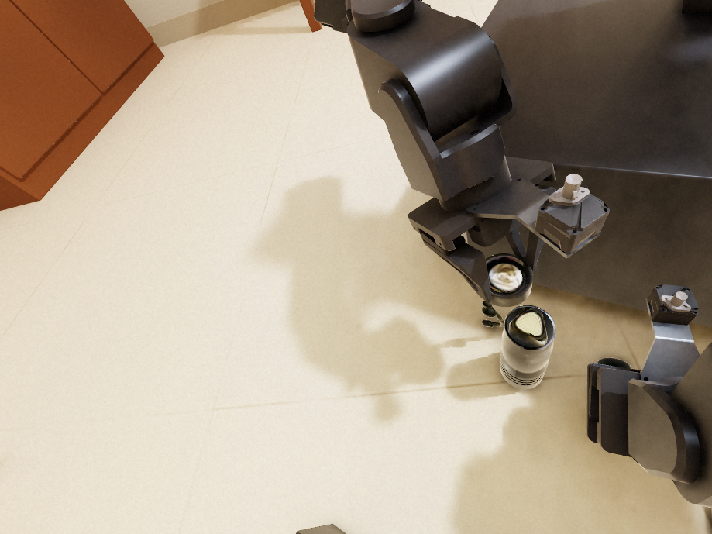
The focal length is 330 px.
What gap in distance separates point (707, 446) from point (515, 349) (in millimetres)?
166

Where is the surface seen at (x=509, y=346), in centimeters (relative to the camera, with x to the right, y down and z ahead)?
(16.3, 8.1, 32.3)

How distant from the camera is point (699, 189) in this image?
0.21 meters

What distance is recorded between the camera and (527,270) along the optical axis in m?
0.28

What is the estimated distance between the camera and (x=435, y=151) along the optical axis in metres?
0.20

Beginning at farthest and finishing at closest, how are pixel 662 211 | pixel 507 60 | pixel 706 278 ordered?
pixel 507 60 → pixel 706 278 → pixel 662 211

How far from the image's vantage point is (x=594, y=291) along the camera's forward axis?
14.58 inches

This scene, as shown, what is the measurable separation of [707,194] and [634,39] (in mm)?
224

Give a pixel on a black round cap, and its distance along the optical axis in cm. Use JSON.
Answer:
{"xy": [503, 267], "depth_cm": 29.0}

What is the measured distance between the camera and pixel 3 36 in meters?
1.20

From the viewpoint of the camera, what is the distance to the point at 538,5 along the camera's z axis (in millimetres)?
420

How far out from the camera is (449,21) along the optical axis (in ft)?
0.64

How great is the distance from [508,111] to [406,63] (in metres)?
0.07

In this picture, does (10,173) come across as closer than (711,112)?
No

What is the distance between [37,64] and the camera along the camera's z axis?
4.204 feet

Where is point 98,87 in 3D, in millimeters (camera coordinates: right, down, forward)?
(-1037, -747, 1475)

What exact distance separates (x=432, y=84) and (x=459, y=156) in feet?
0.15

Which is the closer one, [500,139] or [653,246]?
[500,139]
